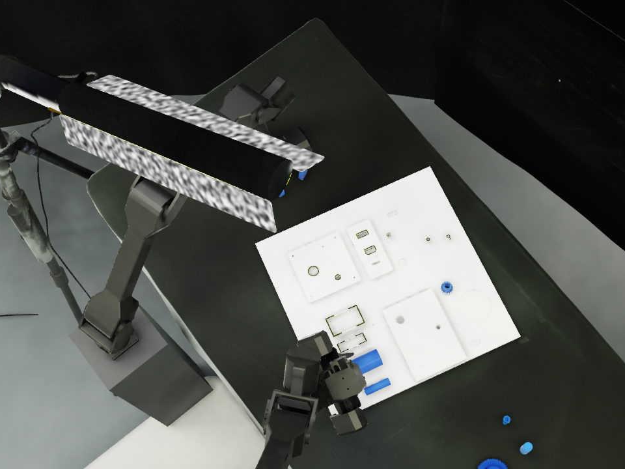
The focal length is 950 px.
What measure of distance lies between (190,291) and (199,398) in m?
0.520

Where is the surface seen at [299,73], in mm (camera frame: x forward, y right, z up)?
(2007, -27, 340)

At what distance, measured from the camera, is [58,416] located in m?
2.562

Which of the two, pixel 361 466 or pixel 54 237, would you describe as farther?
pixel 54 237

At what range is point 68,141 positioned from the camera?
1246mm

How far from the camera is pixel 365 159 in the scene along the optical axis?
1.932 meters

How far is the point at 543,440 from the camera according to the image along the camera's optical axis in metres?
1.728

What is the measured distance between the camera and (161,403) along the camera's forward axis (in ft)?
6.962

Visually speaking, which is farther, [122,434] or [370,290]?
[122,434]

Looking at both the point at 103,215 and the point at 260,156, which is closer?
the point at 260,156

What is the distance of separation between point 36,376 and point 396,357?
122.9 cm

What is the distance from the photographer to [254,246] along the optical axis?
1889 mm

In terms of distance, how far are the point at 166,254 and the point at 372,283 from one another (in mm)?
414

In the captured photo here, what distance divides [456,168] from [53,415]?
4.276 ft

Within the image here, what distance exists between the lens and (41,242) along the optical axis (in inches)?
78.01

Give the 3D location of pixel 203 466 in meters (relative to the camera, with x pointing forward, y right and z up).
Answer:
(2.272, -0.260, -0.553)

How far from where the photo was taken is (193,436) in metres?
2.297
